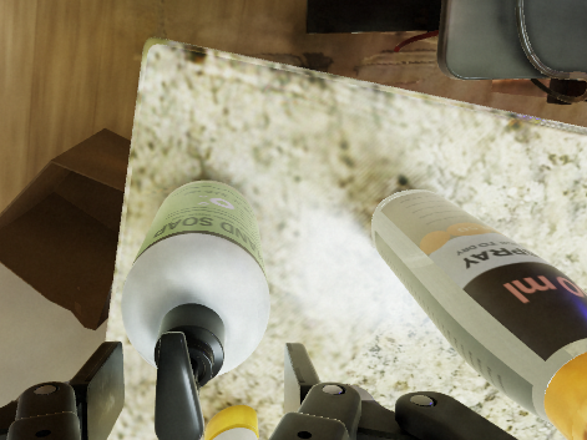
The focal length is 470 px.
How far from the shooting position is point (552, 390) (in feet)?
0.535

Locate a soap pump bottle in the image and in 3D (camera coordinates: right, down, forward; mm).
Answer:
(197,216), at (-49, -3, 224)

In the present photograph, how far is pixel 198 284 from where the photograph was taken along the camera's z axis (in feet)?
0.606

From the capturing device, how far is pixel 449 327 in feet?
0.701

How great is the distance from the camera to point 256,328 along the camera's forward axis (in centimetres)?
19.9

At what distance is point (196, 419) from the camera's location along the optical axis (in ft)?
0.452

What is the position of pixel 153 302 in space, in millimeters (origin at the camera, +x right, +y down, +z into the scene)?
(-58, 32, 184)

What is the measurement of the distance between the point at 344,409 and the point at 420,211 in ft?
0.623

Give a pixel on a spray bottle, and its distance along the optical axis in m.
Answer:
(550, 323), 0.174 m

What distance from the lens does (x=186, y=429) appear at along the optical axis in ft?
0.452

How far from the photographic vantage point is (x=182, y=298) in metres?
0.184

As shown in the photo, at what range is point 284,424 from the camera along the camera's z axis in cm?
8.6

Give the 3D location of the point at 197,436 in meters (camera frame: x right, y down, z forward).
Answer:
(-0.031, 0.064, 0.140)

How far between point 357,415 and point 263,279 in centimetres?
10.8
